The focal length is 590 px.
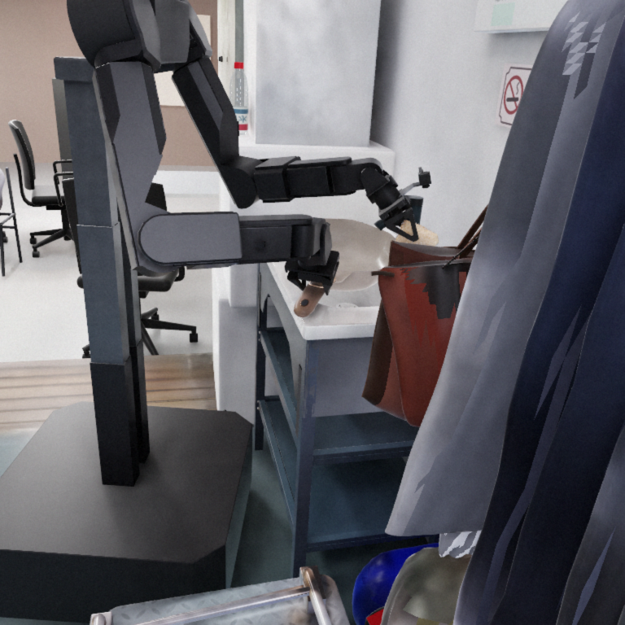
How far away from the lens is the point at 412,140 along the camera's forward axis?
172.9 centimetres

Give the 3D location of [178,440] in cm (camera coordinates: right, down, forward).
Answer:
(-38.2, 36.6, 169.4)

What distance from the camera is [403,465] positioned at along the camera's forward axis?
1725mm

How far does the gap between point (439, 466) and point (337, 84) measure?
54.24 inches

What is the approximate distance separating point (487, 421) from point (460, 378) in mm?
69

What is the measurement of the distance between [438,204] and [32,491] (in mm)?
1261

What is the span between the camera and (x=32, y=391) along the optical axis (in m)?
2.33

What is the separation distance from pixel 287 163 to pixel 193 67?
294 mm

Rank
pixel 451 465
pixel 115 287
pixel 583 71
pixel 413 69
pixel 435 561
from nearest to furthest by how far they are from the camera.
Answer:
pixel 583 71 → pixel 451 465 → pixel 435 561 → pixel 115 287 → pixel 413 69

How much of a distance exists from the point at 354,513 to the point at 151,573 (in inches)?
20.27

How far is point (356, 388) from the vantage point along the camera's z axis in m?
1.26

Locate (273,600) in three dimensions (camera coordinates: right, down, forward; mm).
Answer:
(-78, 567, 1171)

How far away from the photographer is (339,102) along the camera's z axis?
180.8 cm

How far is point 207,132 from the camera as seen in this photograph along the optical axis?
4.503ft

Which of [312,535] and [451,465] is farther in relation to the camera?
[312,535]

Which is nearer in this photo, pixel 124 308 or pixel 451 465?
pixel 451 465

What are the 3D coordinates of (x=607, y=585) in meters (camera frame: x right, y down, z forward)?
(0.254, 0.235, 0.511)

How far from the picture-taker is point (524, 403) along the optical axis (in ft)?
2.01

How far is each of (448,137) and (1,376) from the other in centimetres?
198.7

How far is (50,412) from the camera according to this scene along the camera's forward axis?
2207mm

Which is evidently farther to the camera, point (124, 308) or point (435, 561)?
point (124, 308)

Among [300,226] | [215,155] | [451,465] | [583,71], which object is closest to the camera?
[583,71]

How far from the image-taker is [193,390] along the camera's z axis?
7.892ft
